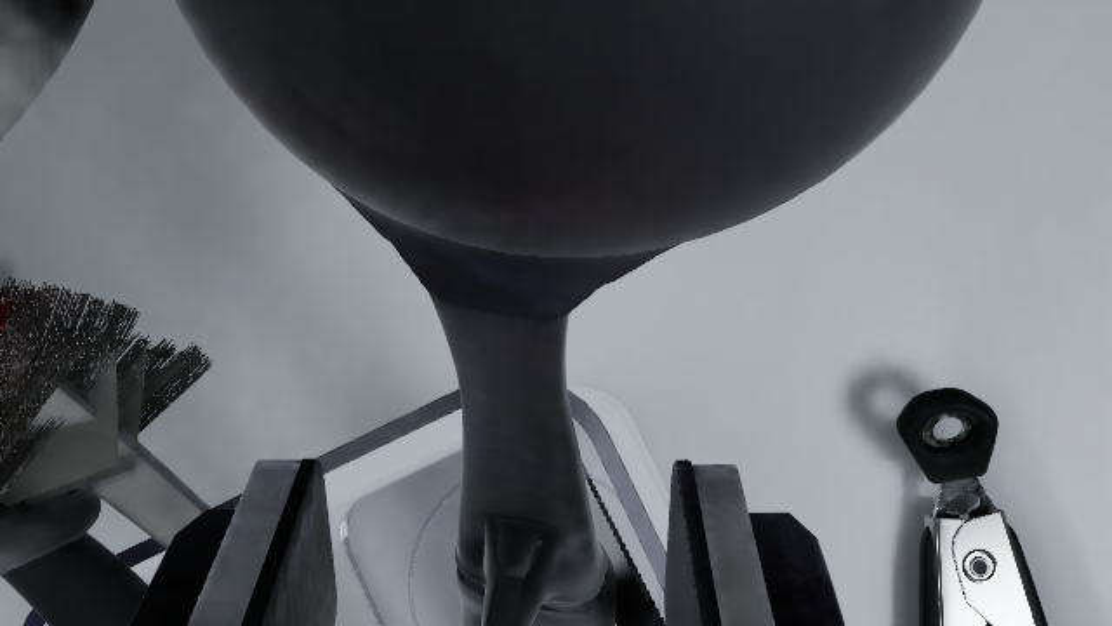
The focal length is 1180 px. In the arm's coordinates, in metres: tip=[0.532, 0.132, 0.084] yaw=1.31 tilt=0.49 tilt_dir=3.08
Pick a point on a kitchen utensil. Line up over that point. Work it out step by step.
Kitchen utensil: at (63, 506)
Spot straight below the gripper: (555, 480)
Offset right in the picture ≈ -0.068 m
Offset up in the picture ≈ -0.002 m
Picture right, in the arm's axes = (cos(yaw), sin(yaw)) = (cos(1.31), sin(1.31)) = (0.258, 0.966)
Picture up, in the arm's axes = (-sin(yaw), cos(yaw)) = (-0.966, 0.258)
Move = offset right * picture right + offset up * picture up = -0.068 * (0.258, 0.966) + (-0.002) * (-0.966, 0.258) = (-0.016, -0.066) m
New position = tip + move = (0.532, 0.132) + (-0.016, -0.066) = (0.516, 0.066) m
Length of the move = sqrt((-0.016)^2 + (-0.066)^2) = 0.068 m
Already lined up (within 0.02 m)? 0.068 >= 0.02, so no
